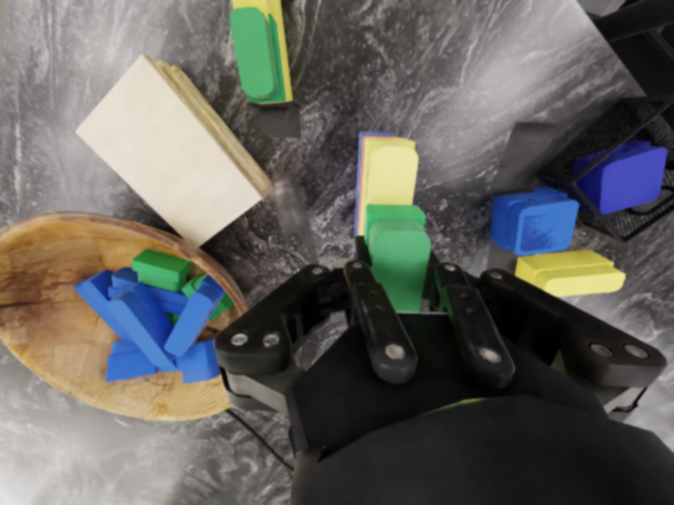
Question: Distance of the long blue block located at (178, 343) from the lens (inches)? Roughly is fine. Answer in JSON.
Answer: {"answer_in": 15}

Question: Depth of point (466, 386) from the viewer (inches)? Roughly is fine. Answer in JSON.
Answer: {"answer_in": 3}

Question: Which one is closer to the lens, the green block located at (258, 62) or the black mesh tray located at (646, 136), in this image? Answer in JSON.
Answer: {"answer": "green block"}

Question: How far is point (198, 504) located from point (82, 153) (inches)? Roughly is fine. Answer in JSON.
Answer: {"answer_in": 37}

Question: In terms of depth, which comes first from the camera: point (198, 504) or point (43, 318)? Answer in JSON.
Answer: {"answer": "point (43, 318)"}

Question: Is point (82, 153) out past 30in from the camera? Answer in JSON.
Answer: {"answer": false}

